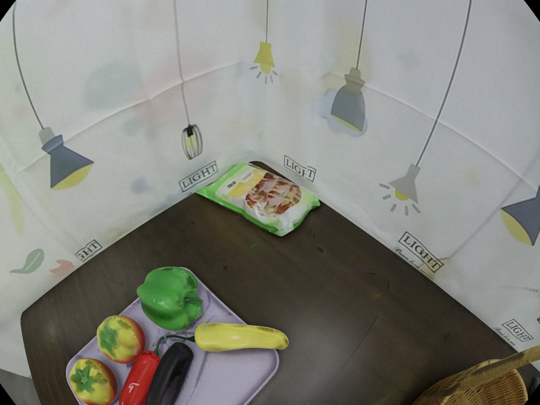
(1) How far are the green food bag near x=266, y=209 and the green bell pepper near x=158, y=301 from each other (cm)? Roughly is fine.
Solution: 24
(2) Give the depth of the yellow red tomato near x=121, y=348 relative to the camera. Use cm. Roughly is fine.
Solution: 19
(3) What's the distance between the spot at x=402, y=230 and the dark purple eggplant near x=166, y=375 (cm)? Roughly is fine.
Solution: 41
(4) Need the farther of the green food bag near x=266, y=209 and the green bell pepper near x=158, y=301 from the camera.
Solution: green food bag
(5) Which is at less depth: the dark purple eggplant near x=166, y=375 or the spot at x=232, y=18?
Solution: dark purple eggplant near x=166, y=375
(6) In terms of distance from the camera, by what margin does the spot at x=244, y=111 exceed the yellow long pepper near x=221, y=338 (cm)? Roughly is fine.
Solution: 22
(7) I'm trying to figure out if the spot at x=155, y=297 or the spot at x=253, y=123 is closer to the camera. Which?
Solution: spot at x=155, y=297
